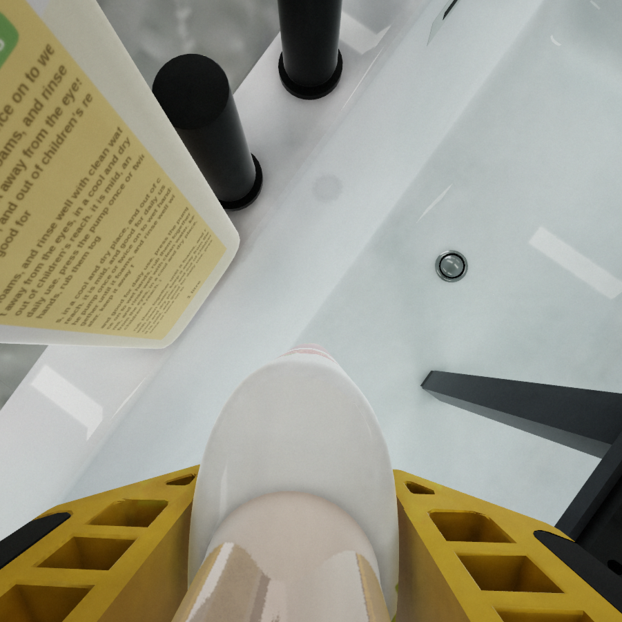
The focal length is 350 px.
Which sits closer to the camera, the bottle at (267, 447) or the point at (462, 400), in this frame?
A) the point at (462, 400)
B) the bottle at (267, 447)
B)
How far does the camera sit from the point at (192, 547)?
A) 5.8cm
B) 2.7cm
A)
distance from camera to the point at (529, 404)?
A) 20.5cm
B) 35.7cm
B)
